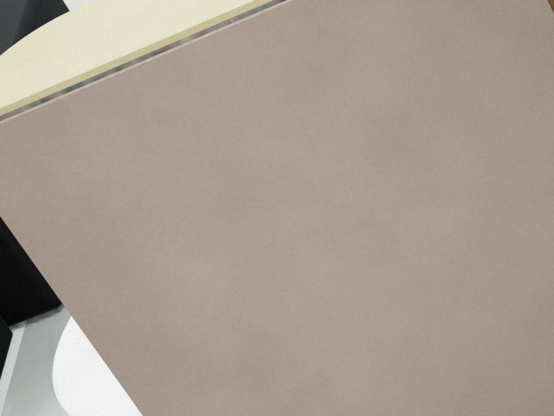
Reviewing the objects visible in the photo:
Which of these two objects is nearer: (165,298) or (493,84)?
(493,84)

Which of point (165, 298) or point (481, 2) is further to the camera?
point (165, 298)

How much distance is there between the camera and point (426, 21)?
6.576 feet

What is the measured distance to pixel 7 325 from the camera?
3.785 meters

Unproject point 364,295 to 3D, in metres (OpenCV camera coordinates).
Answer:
(0.093, 0.093, 2.201)

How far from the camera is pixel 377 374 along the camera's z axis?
7.425 ft

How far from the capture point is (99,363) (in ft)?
8.080

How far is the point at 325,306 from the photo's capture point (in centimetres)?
221.3

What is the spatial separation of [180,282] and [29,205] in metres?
0.181

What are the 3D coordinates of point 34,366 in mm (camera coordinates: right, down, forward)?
(-429, 281, 3673)

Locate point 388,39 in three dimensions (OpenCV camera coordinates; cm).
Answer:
(10.8, -16.3, 201.9)

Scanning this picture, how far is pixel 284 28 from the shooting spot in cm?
201.8

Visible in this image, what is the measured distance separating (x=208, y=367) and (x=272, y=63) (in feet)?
1.303

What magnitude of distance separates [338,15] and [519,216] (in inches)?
11.78

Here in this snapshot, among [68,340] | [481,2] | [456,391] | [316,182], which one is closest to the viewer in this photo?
[481,2]

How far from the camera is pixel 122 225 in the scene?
7.106 ft

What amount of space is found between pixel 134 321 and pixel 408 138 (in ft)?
1.242

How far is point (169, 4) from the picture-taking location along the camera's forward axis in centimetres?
209.9

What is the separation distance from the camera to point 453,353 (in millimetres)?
2240

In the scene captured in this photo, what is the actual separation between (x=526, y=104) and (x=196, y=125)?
331mm

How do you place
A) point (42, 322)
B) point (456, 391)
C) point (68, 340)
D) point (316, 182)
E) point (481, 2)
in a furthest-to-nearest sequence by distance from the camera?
point (42, 322), point (68, 340), point (456, 391), point (316, 182), point (481, 2)

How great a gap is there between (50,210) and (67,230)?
0.096 feet

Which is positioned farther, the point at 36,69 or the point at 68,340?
the point at 68,340
